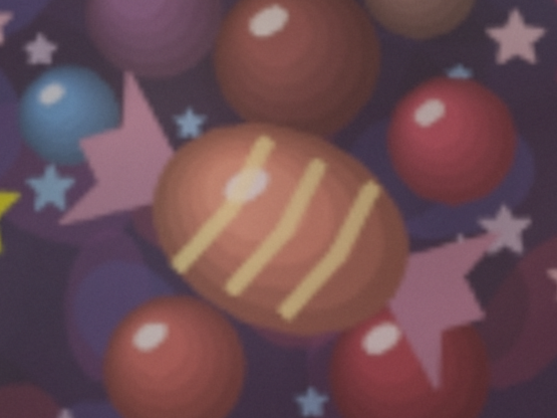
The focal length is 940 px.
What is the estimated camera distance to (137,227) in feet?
0.316

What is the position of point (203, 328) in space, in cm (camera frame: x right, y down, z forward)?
(-0.8, 1.2, 9.6)

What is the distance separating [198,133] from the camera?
97 mm

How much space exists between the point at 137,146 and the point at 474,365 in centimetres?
4.1

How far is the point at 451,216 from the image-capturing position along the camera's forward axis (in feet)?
0.319

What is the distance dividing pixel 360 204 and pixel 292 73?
0.051ft

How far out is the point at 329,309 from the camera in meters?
0.096

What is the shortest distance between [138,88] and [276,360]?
0.031 meters

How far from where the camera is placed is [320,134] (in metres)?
0.097

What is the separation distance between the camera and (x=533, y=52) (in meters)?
0.099

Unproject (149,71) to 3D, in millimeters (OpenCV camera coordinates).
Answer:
(-14, -14, 98)

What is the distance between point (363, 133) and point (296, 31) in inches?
0.51

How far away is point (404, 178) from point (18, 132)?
0.040 m

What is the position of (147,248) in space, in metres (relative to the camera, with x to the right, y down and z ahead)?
(-0.014, 0.004, 0.096)

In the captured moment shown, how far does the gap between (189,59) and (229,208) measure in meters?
0.016

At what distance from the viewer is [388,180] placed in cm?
9.7

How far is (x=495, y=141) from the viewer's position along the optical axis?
9.8 cm

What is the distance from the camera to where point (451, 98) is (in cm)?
9.8
